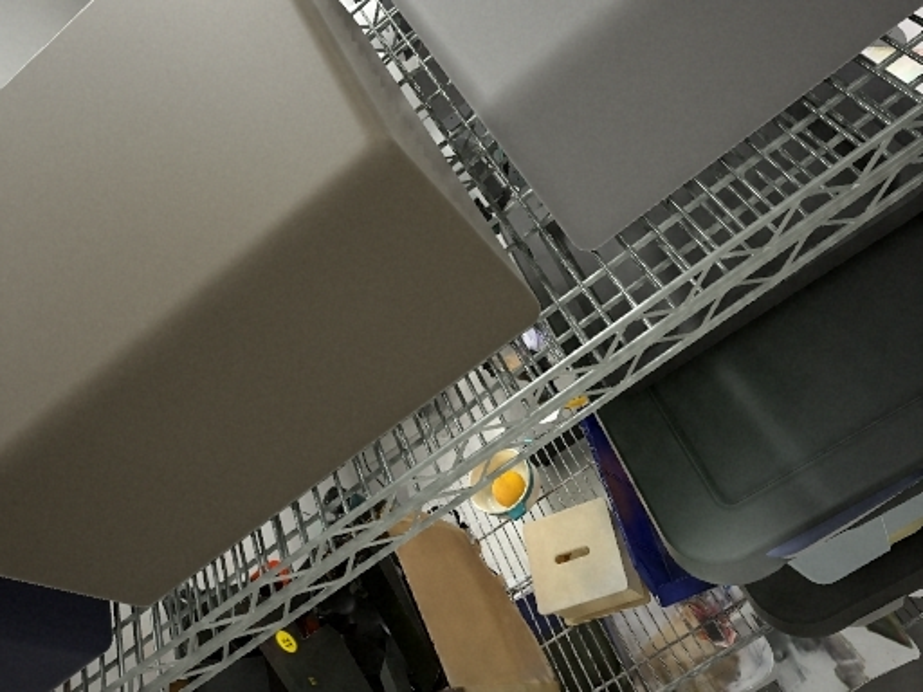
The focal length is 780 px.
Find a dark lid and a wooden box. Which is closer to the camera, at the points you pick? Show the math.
Dark lid: pixel (857, 368), depth: about 66.7 cm
Wooden box: pixel (615, 581), depth: about 117.7 cm
Depths: 66.7 < 117.7
Closer: dark lid
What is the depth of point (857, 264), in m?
0.709
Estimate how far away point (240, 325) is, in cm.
42.6
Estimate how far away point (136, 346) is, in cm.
41.7
